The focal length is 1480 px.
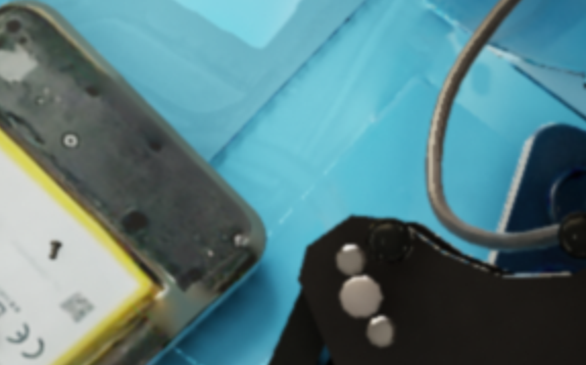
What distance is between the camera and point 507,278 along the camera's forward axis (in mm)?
192

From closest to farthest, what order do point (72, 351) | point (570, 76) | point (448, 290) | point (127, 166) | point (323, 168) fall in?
1. point (448, 290)
2. point (72, 351)
3. point (127, 166)
4. point (323, 168)
5. point (570, 76)

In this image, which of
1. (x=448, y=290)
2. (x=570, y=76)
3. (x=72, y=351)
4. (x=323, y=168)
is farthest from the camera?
(x=570, y=76)

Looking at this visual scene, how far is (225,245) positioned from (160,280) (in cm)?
1.6

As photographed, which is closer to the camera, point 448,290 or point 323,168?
point 448,290

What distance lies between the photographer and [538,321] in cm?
19.1

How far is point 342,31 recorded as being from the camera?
33.6cm

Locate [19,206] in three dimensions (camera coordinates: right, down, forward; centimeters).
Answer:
(-5.3, 0.5, 28.7)

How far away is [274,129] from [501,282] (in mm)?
134

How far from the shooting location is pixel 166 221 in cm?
29.3

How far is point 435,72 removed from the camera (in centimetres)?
33.6

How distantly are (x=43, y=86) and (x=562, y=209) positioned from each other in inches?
4.37

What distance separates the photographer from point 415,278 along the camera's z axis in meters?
0.19

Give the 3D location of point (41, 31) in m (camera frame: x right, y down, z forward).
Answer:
(-0.053, -0.032, 0.308)

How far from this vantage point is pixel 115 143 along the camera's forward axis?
11.78 inches

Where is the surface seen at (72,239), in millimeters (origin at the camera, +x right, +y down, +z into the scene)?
(-43, 11, 286)

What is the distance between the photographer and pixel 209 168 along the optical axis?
0.30 m

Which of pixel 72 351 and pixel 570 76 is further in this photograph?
pixel 570 76

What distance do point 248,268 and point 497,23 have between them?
0.07 m

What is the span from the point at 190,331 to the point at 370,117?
6.6 centimetres

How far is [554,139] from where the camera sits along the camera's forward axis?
1.052 feet

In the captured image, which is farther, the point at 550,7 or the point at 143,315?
the point at 550,7

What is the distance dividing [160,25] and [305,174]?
0.05 m
